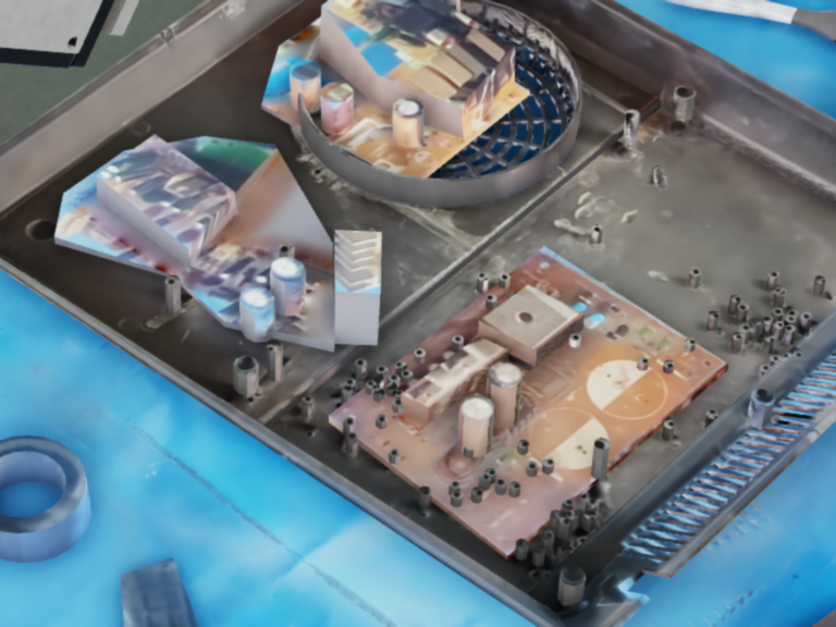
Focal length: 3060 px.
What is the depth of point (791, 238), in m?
1.318
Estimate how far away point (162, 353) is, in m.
1.263
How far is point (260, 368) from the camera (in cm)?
125.7
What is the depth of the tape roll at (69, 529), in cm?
127.7
